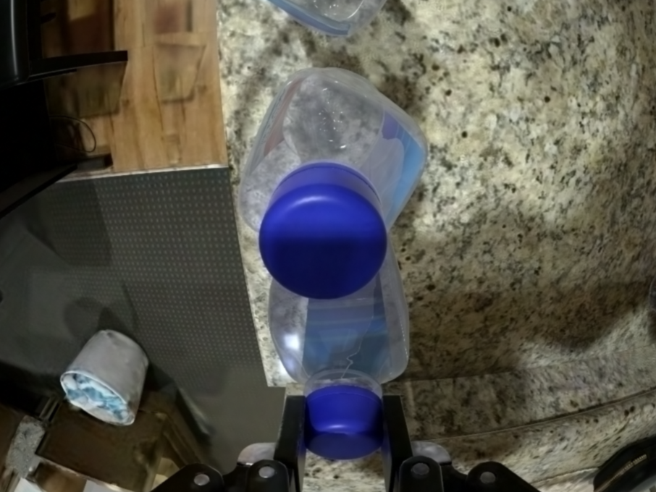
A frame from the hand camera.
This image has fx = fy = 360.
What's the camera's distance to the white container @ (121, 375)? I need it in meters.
About 1.379 meters

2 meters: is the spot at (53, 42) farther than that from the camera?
No

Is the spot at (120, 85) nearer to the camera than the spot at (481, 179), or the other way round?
The spot at (481, 179)

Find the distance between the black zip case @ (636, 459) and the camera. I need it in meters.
About 0.262 meters

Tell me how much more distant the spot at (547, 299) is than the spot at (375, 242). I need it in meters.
About 0.235 meters

